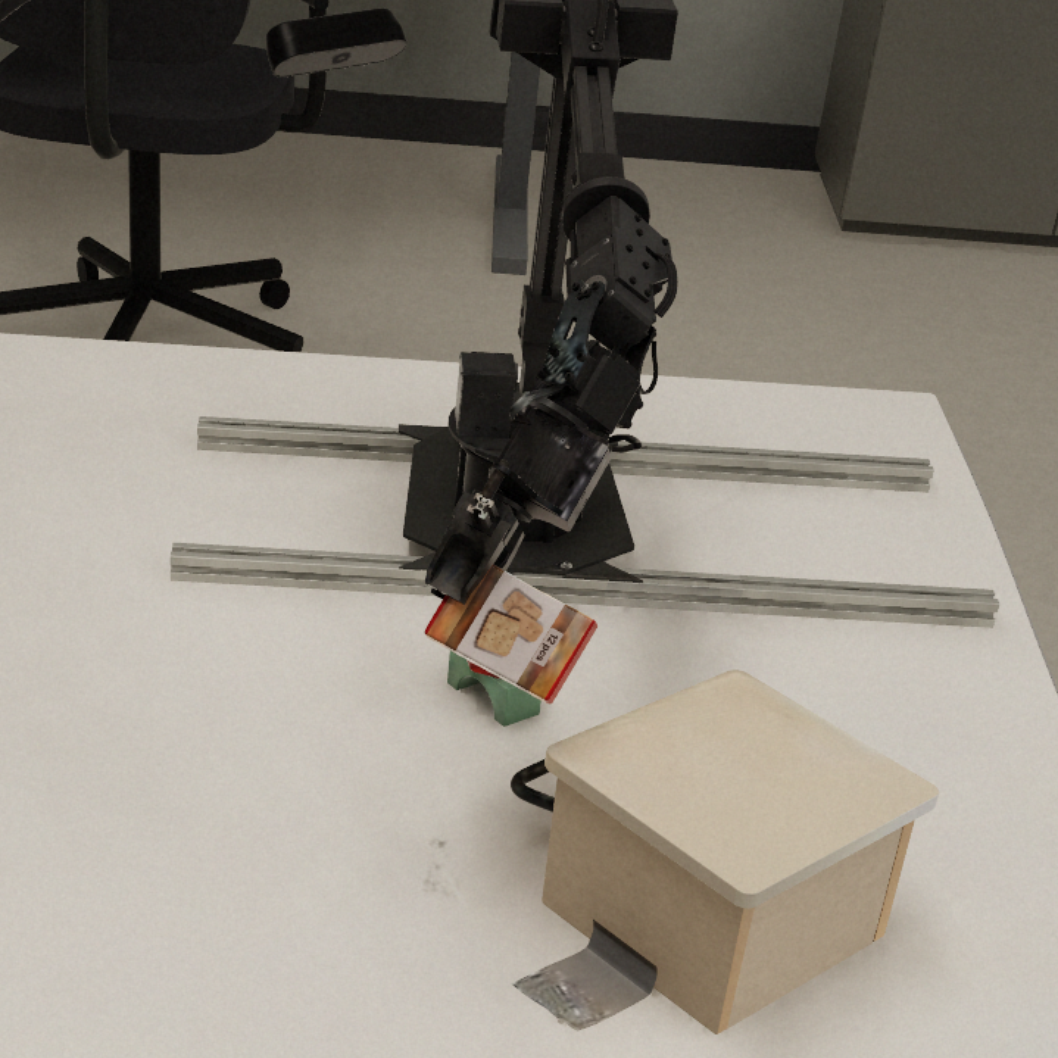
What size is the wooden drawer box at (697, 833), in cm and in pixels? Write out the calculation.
Real size ≈ 21.3 cm
Opposite edges: (550, 745), (875, 940)
Apparent size = √((875 - 550)² + (940 - 745)²) = 379 px
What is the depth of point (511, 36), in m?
1.139
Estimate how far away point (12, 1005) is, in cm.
98.4
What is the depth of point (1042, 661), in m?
1.318
